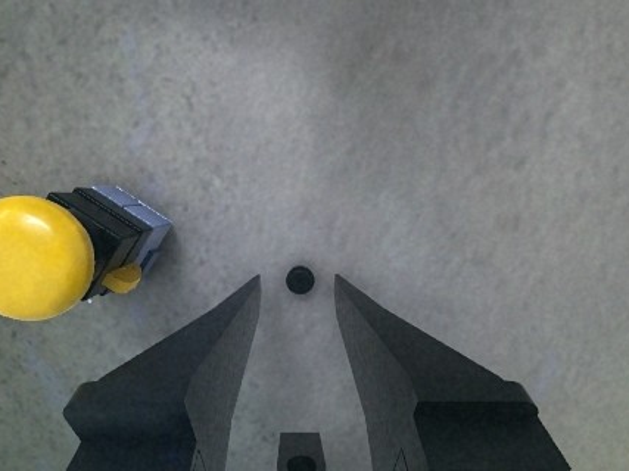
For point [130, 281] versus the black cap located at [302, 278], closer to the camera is point [130, 281].
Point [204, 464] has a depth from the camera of 8.4 cm.
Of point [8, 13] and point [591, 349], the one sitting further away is point [591, 349].
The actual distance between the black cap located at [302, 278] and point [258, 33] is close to 12.1 cm.
